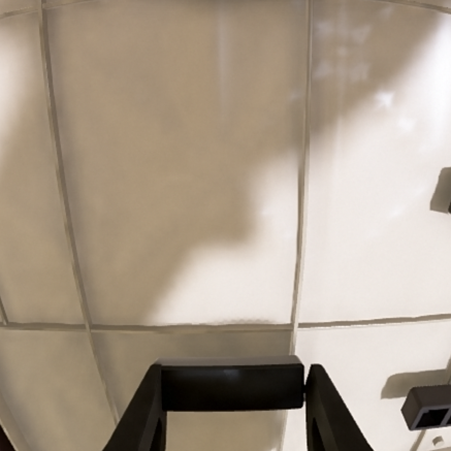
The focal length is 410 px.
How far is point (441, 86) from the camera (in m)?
0.10
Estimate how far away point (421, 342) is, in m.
0.14
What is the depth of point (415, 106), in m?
0.10
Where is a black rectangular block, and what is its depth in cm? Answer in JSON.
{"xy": [251, 384], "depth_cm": 10.9}
